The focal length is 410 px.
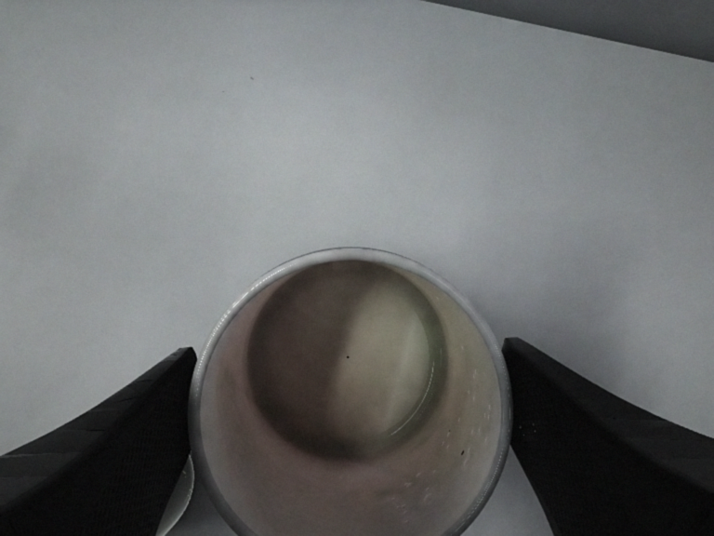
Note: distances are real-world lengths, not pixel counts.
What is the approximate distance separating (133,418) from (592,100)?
264 mm

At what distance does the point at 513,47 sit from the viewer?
239 millimetres

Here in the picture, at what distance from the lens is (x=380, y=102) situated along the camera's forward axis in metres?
0.24

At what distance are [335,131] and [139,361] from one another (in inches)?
6.84

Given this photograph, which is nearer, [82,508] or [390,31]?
[82,508]

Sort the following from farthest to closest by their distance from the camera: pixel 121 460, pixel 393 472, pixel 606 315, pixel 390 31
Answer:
pixel 390 31 > pixel 606 315 > pixel 393 472 > pixel 121 460

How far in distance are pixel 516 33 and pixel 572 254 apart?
13.1cm

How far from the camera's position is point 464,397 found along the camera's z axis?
148mm

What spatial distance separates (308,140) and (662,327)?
22.0 cm

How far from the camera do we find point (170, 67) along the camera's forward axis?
25.2 cm

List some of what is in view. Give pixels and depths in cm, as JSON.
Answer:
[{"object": "mug", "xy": [339, 342], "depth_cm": 18.6}]

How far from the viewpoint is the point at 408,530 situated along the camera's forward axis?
114 millimetres

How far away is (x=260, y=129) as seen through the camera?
9.62 inches

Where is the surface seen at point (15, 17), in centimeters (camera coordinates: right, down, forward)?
(-21.6, -15.9, 26.2)

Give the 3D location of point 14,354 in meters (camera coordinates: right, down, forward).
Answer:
(-0.200, 0.050, 0.242)

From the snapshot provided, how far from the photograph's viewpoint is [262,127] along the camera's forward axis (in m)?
0.24

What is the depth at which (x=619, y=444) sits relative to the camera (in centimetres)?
7.0
